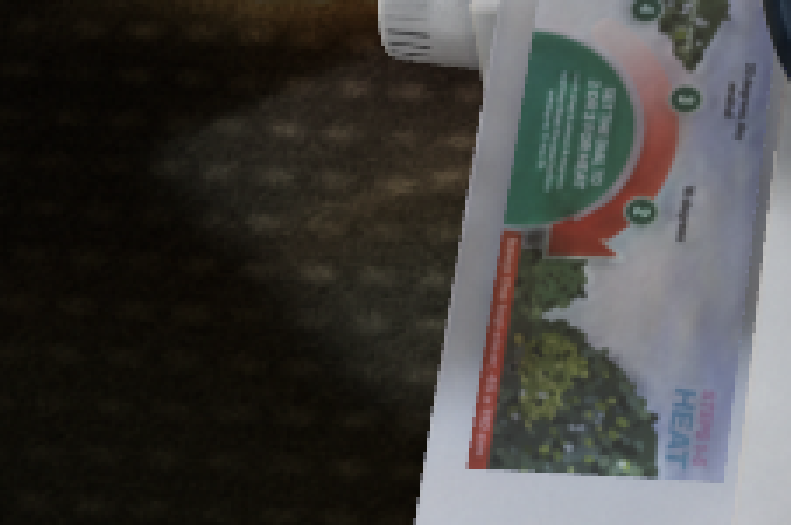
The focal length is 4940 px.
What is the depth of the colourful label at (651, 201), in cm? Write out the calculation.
Actual size ~ 7.7 cm
Endpoints: (511, 185), (755, 214)
Size in the image = sqrt((755 - 511)**2 + (214 - 185)**2) = 246 px
Depth = focal length * actual size / size in the image = 4940 * 7.7 / 246 = 154.6 cm
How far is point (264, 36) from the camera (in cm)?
231.6
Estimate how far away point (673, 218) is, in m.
1.525
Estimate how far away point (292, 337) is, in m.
2.216
